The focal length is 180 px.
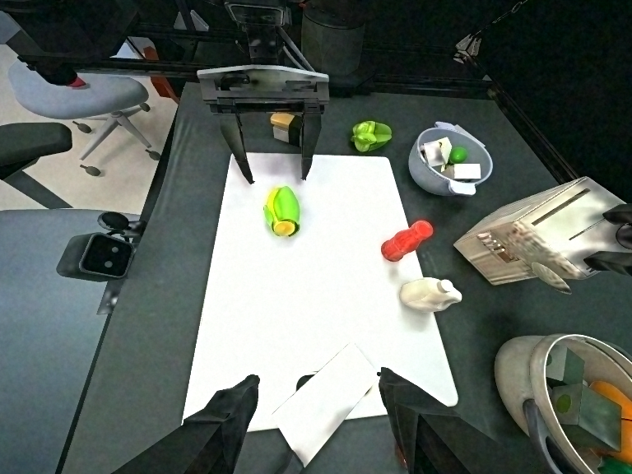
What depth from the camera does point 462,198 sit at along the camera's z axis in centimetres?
32.1

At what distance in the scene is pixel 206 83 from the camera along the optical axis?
20.7 centimetres

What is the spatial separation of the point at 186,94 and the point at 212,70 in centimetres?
24.2

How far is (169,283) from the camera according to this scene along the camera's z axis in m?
0.222

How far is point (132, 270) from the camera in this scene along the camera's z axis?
0.733 feet

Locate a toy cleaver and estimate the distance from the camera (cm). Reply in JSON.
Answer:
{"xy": [325, 388], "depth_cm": 18.7}

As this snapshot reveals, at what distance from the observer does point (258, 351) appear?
7.75 inches

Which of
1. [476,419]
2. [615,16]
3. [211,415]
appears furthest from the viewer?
[615,16]

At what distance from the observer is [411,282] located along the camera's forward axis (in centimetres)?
21.8

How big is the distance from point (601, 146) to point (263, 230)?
1.967 feet

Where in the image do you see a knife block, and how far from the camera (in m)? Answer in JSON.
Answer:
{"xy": [547, 225], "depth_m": 0.171}

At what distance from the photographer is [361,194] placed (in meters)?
0.296

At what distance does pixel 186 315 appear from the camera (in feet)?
0.688

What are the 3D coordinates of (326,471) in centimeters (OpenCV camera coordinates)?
(0.9, 21.7, 16.9)

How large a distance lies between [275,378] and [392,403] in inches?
6.31

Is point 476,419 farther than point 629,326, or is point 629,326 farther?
point 629,326

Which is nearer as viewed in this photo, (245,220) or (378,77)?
(245,220)

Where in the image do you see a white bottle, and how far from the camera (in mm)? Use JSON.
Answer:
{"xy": [435, 291], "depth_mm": 181}

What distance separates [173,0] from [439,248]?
0.767 m

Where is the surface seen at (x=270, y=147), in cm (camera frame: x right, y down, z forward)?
(-8.2, -16.0, 32.8)
